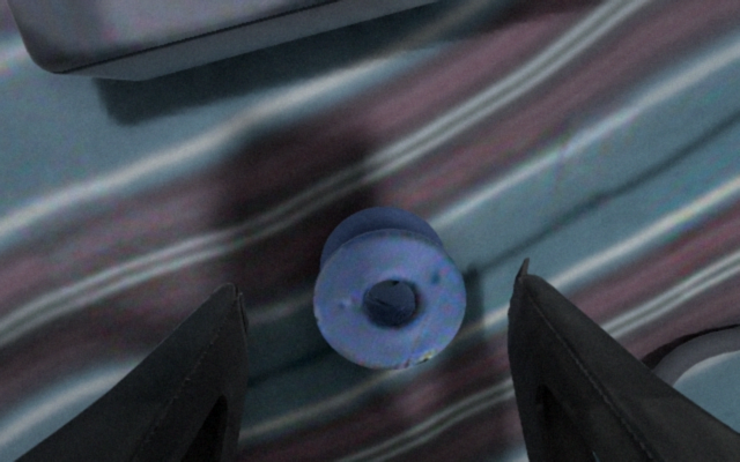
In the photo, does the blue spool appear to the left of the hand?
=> No
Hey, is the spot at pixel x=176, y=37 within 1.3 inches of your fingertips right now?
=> No
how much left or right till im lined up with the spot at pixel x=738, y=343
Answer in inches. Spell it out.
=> Three inches right
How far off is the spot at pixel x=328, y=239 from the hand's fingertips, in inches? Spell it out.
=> One inch
